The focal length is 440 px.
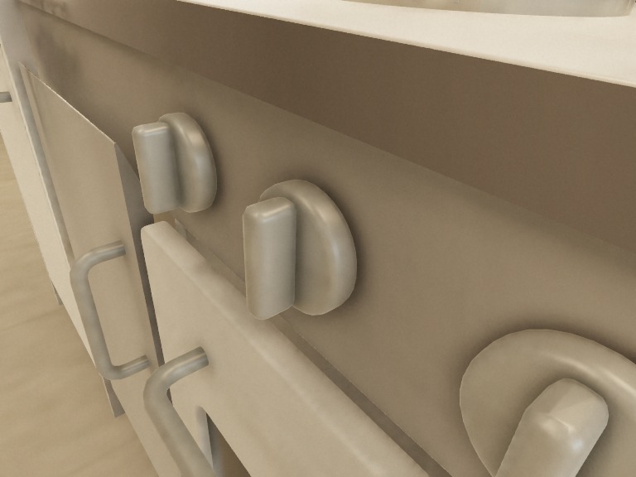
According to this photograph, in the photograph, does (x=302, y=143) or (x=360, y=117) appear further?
(x=302, y=143)

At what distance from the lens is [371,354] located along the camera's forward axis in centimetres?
11.7

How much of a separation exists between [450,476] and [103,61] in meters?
0.335

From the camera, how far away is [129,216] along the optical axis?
0.730ft

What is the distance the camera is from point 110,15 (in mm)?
179

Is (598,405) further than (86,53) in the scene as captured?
No

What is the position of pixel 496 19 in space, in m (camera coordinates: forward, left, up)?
(0.117, -0.047, 0.058)

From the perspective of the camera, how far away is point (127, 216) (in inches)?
8.78

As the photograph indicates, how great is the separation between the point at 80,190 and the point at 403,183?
27.8 centimetres

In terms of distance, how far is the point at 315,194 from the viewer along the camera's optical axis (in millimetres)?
107

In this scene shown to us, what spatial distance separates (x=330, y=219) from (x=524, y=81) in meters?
0.053

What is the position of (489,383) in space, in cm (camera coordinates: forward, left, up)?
(7.7, -3.0, -2.5)

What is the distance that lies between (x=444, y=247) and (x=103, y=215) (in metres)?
0.241

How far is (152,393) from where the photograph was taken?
17.1cm

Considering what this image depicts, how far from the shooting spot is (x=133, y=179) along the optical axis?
21.6 cm

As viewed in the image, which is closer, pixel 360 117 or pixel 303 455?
pixel 360 117

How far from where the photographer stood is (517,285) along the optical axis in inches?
3.04
